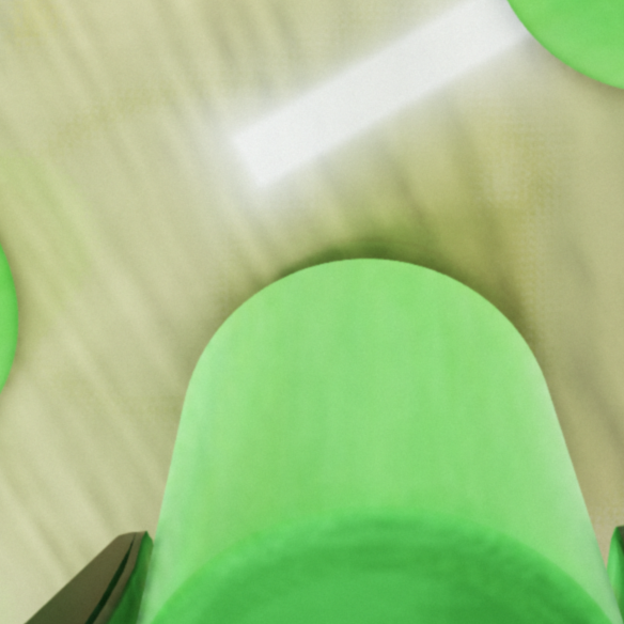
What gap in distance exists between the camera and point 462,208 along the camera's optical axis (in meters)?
0.164

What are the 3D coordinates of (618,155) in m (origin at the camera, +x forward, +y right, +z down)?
(0.161, 0.050, -0.026)

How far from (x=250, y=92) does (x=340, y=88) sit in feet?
0.049

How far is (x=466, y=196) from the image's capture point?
0.164 metres

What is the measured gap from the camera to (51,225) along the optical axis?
0.169 m

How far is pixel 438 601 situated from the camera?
2.90 inches

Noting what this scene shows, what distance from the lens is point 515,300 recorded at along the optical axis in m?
0.167

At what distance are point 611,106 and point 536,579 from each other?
0.106 meters

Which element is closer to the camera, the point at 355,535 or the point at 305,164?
the point at 355,535

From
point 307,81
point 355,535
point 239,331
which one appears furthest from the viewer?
point 307,81

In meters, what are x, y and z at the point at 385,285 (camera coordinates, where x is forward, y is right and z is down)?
(0.138, 0.010, -0.004)

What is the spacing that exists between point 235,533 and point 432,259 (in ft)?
0.321

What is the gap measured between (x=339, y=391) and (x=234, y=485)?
17 millimetres

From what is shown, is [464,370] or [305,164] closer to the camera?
[464,370]

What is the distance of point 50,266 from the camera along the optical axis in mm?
170

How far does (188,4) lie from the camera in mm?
159

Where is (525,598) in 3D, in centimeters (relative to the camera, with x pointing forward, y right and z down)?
(7.3, 1.6, 2.2)

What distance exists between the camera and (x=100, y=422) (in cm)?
17.7

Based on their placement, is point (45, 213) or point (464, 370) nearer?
point (464, 370)

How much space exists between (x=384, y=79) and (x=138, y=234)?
49 mm

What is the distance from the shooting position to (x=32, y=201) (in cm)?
16.8

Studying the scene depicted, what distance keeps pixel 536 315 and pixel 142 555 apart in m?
0.095

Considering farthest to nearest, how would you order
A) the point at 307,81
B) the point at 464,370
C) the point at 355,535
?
the point at 307,81 > the point at 464,370 > the point at 355,535
